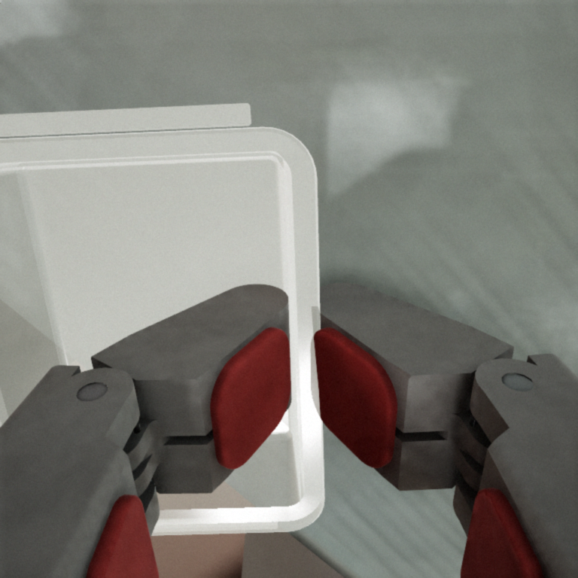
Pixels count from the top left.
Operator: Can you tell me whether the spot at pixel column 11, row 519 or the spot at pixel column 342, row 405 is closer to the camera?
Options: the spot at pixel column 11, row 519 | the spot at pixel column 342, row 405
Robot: the spot at pixel column 11, row 519
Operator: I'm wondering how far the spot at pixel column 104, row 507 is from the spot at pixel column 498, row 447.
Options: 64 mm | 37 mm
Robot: 64 mm
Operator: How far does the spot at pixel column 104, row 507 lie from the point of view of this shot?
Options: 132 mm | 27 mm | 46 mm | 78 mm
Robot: 78 mm
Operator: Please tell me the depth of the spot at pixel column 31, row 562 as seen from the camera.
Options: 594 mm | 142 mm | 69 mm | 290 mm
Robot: 69 mm
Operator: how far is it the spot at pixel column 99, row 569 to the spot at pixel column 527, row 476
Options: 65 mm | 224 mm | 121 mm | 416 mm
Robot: 65 mm
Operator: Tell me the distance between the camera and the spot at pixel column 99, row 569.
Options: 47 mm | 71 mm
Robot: 71 mm
